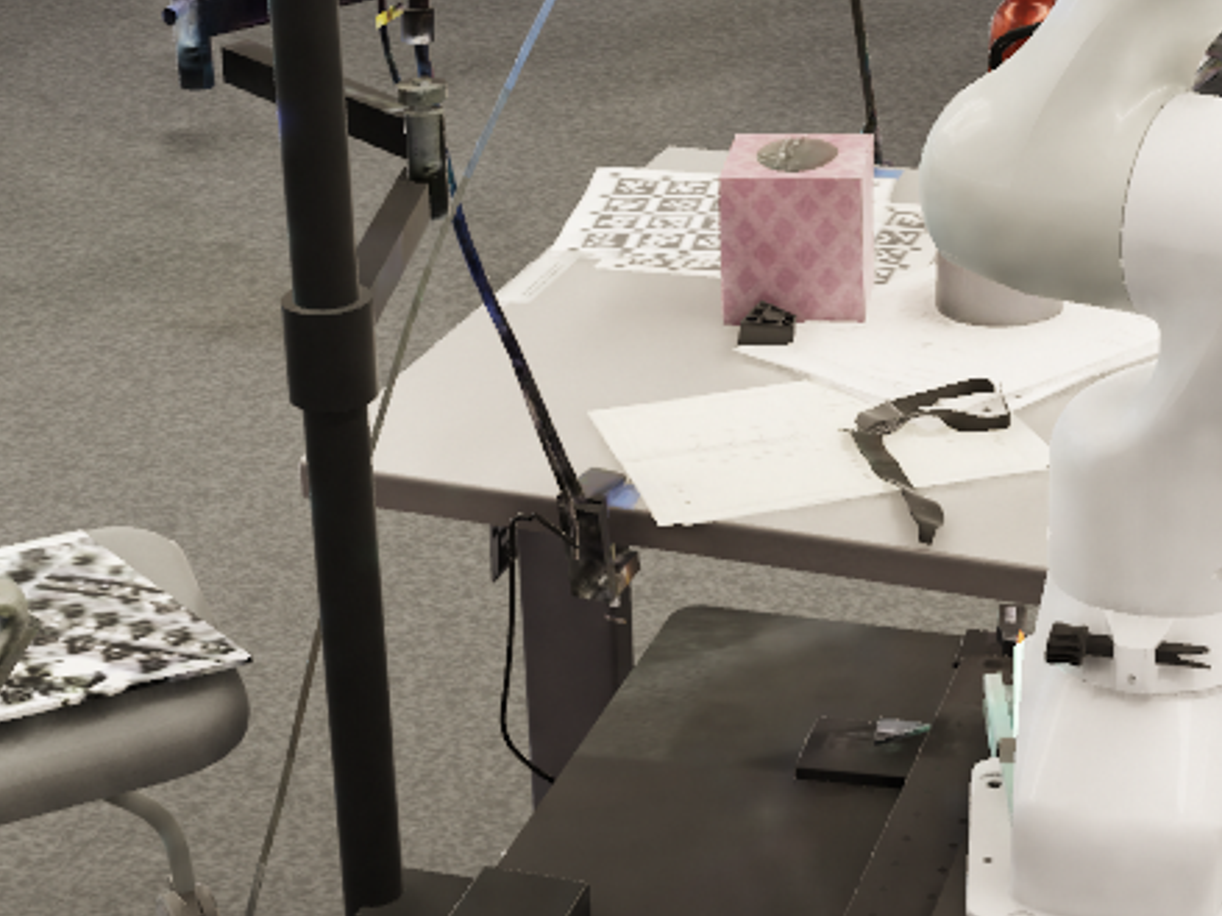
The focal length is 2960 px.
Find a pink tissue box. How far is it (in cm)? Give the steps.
Location: (783, 254)
Edge pixels: (718, 229), (873, 229)
Span in pixels = 873 - 718 = 155 px
True span ≈ 12.9 cm
Distance = focal length * true span / span in pixels = 2960 * 12.9 / 155 = 246.3 cm
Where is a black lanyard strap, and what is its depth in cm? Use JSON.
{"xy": [875, 416], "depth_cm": 219.1}
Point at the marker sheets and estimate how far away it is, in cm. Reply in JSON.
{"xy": [686, 238], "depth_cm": 258.0}
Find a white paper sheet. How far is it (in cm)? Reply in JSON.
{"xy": [669, 463], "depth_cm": 215.2}
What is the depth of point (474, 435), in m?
2.222
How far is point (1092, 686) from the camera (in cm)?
146.4
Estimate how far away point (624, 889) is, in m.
1.548
